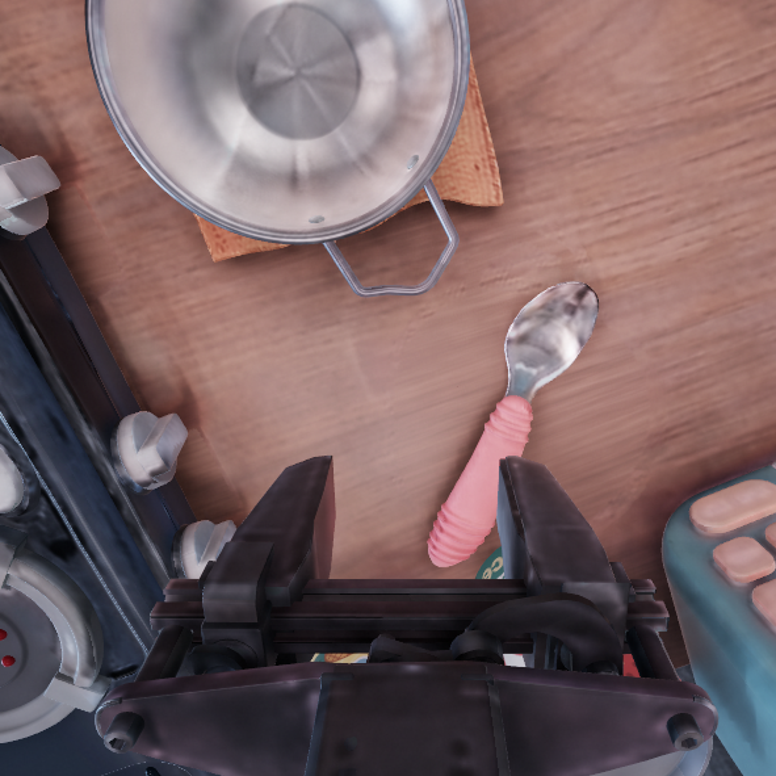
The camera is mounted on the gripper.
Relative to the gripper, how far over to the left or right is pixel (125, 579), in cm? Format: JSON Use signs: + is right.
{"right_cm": -9.5}
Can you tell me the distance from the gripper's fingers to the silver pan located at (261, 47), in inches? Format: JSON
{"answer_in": 5.6}
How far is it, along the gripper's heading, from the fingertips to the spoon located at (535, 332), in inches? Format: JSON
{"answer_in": 3.0}
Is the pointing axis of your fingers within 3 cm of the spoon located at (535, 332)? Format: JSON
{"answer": false}
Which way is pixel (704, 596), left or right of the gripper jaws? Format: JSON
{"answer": "right"}
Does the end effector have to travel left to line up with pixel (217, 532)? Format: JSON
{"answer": true}
